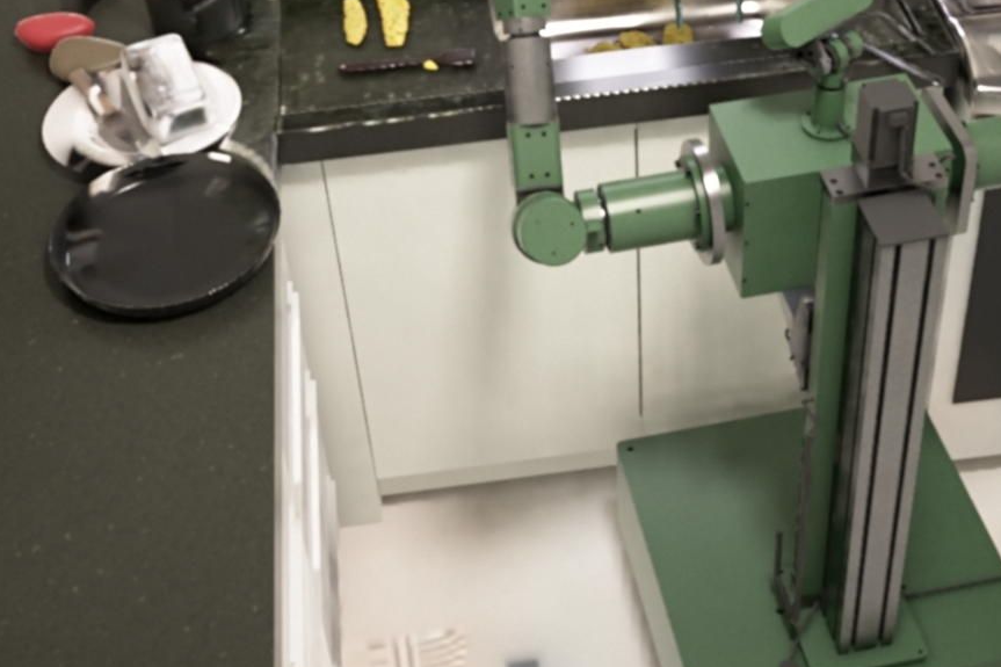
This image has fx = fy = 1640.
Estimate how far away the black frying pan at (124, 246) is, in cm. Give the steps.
Real span ≈ 29.5 cm
Edges: (51, 263), (280, 206)
Span in the image = √((280 − 51)² + (263 − 206)²) = 236 px
Distance = focal length × real span ÷ span in the image = 1640 × 29.5 ÷ 236 = 205.0 cm
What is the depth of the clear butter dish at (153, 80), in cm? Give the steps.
Real span ≈ 10.2 cm
Edges: (133, 102), (198, 75)
Span in the image = √((198 − 133)² + (102 − 75)²) = 70 px
Distance = focal length × real span ÷ span in the image = 1640 × 10.2 ÷ 70 = 239.0 cm
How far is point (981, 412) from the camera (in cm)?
275.7
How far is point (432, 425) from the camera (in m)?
2.726
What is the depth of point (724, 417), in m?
2.799
